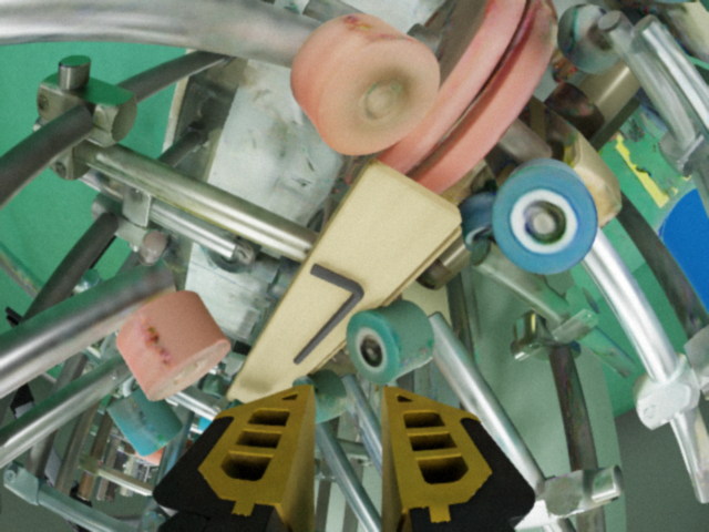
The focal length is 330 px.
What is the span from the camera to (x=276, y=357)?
0.269 meters

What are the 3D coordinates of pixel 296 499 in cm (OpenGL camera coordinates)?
(-1.3, -5.4, -6.1)

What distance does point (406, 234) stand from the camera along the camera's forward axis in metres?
0.167

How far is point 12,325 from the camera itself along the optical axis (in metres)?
0.385

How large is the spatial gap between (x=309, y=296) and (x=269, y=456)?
14.6cm

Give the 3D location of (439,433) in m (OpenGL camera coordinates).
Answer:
(0.022, -0.043, -0.074)

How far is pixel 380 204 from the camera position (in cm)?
15.5

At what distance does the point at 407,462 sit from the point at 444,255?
34.5cm

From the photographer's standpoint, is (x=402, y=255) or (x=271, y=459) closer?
(x=271, y=459)

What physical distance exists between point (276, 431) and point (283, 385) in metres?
0.253

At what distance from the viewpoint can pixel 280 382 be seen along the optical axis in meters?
0.306

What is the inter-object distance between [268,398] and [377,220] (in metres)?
0.101

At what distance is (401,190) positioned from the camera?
0.487 feet

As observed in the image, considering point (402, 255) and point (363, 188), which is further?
point (402, 255)

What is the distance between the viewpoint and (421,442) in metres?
0.076

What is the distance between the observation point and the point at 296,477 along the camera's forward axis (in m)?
0.064
